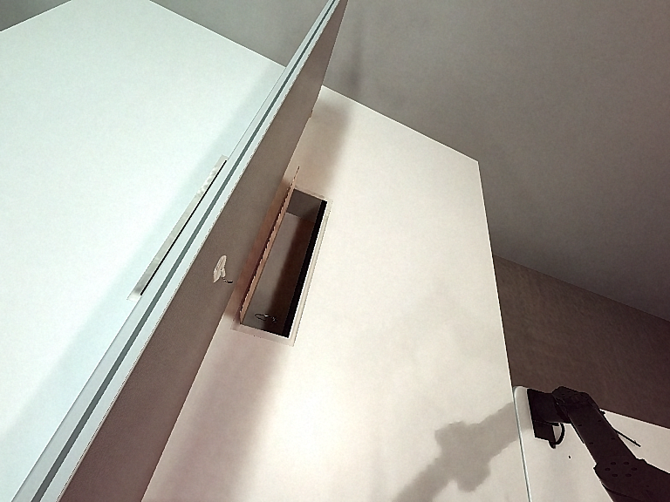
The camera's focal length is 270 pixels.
[request] What's the depth to point (401,301)?
[reply] around 651 mm
[request] Does point (303,315) lie beyond 840 mm of the camera? (yes/no)
[reply] no
[request] Is point (447,292) nearer the camera than point (160,280) is? (yes/no)
[reply] no
[request] If you measured from the camera, would point (106,492) or point (198,55) be closer?
[reply] point (106,492)
